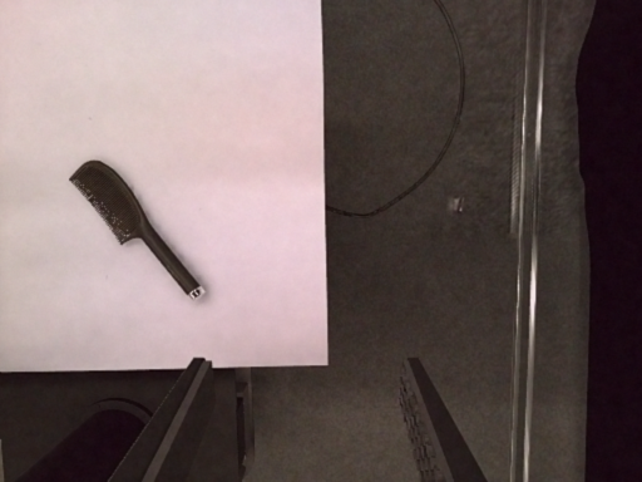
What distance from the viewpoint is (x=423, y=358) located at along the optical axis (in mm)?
1106

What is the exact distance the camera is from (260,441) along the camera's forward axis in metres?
1.131

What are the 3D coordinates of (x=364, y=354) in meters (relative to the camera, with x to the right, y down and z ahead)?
(0.130, 0.341, 1.108)

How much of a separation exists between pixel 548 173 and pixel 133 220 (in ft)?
3.585

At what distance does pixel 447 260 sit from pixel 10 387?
1067mm

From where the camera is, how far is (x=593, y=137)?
93.3cm

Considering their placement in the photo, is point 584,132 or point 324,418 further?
point 324,418

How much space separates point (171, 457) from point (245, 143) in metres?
0.393

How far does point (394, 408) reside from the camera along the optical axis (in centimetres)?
111.8

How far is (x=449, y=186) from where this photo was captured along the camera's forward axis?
3.517 ft

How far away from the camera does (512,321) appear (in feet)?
3.592

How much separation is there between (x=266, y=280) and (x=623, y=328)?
935mm

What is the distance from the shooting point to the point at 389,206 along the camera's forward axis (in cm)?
106.7

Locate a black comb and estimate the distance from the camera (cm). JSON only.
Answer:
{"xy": [104, 181], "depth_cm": 44.8}

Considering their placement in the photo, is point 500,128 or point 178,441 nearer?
point 178,441

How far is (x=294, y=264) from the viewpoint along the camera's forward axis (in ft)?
1.497

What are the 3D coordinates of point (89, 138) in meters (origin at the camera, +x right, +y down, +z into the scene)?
(-0.284, -0.125, 0.452)
